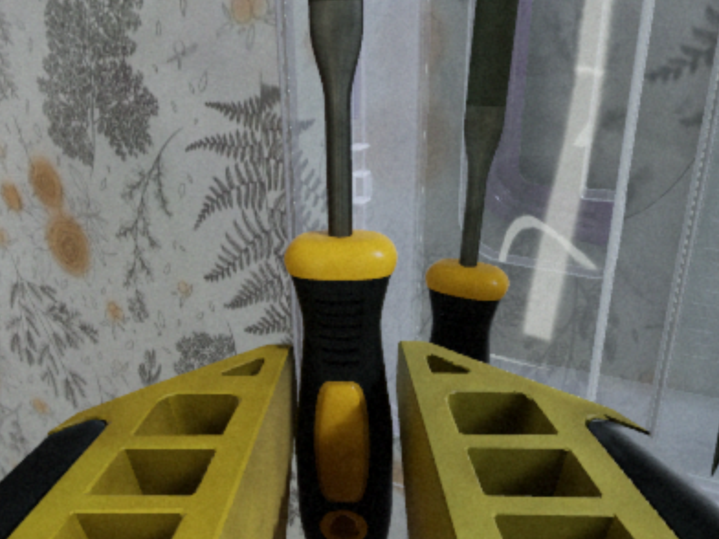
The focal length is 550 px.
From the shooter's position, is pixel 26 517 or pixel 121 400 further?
pixel 121 400

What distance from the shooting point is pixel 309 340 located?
0.09 meters

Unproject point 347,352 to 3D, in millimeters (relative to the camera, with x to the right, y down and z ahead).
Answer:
(-2, 13, 86)

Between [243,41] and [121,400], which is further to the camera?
[243,41]

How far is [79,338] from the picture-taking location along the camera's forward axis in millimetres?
373

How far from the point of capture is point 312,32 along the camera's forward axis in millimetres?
75

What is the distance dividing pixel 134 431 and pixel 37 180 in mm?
335

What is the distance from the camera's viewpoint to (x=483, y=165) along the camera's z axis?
0.11 meters

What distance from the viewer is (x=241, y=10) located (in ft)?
0.81

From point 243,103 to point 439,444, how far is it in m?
0.23

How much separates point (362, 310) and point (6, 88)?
13.54 inches

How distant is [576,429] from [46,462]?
0.195 feet

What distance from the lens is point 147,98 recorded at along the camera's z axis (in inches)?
11.18

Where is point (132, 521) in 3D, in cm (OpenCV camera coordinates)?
(-2.2, 2.4, 5.3)

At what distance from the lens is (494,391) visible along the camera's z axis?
7.5cm

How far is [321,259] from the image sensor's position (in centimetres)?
8.1

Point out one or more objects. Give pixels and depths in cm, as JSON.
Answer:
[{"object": "long yellow black file", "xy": [316, 263], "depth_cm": 8.1}]

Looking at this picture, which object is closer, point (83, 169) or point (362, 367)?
point (362, 367)
